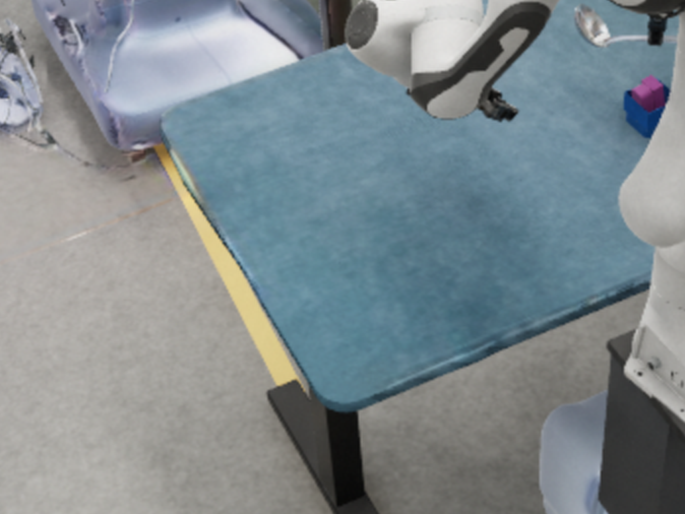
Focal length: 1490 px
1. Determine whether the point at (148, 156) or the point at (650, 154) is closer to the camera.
the point at (650, 154)
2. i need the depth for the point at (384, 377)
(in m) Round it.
2.1 metres
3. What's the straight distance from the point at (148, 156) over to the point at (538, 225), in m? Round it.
1.5 metres
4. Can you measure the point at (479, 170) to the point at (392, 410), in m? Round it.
0.8 metres
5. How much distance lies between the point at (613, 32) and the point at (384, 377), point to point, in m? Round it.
0.8 metres
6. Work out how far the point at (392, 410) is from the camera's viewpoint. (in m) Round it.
3.0 metres
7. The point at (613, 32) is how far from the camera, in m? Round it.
2.6 metres
